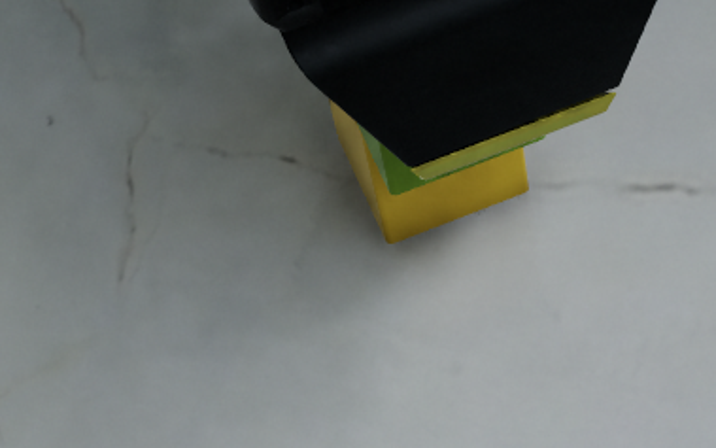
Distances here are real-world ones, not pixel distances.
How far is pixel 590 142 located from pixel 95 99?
11.0cm

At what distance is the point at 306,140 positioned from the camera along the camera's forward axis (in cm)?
47.9

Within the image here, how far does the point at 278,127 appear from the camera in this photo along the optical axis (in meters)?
0.483

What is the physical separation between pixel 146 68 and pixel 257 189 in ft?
0.144

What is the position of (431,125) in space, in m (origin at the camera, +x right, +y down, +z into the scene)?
(0.011, -0.015, 0.347)

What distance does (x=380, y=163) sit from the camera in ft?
1.367

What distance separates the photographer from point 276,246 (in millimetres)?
465

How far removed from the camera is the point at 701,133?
18.35 inches

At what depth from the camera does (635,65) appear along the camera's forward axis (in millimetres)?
478

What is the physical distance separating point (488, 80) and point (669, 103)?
13.7 centimetres

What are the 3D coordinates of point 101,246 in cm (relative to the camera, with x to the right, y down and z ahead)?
(-5.4, 0.5, 47.1)

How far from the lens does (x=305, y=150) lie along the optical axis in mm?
478

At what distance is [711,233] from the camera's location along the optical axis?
0.452 m

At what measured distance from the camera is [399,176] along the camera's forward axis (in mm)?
416

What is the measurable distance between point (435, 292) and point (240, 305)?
4.0cm

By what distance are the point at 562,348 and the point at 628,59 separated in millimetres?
103

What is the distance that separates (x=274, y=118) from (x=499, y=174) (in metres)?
0.056

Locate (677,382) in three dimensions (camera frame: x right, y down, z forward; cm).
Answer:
(6.2, 3.1, 43.4)
